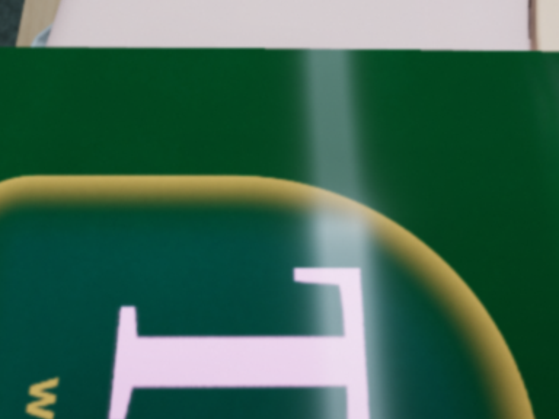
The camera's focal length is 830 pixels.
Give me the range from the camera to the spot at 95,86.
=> 7.7 cm
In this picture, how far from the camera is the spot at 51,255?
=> 6.9 cm
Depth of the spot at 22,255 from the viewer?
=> 6.9 cm
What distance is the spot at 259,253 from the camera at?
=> 6.9 cm
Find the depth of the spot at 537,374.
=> 6.4 cm
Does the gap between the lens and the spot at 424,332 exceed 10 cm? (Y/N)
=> N
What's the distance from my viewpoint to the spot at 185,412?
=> 6.3 cm
